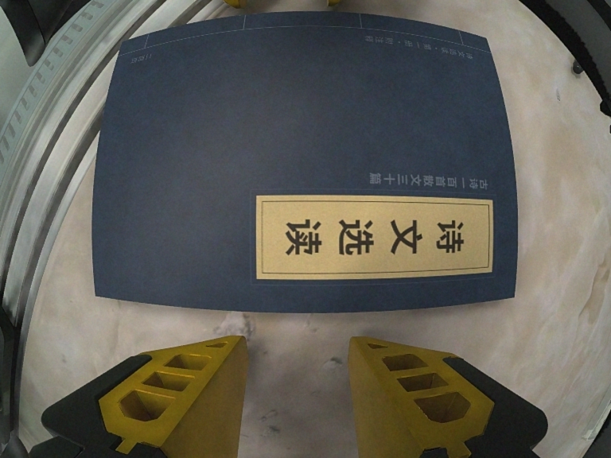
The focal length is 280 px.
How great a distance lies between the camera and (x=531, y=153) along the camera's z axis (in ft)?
0.342

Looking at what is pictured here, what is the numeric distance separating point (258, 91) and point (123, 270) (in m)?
0.088

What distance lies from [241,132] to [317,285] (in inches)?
2.40

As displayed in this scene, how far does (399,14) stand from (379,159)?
87 mm

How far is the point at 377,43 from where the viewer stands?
9.4 cm

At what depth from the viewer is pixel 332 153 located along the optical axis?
94 mm

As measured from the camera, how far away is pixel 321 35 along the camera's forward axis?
0.094m

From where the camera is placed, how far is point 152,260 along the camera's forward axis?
9.5 cm

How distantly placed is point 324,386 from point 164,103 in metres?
0.135

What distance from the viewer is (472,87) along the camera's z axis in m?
0.094

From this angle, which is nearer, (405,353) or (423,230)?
(405,353)

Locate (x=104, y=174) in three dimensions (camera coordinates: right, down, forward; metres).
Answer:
(-0.086, -0.023, 0.095)

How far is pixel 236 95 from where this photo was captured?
0.310 ft

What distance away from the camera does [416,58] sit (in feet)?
0.308

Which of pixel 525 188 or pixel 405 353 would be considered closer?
pixel 405 353

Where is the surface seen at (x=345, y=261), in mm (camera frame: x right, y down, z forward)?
(14, 11, 94)
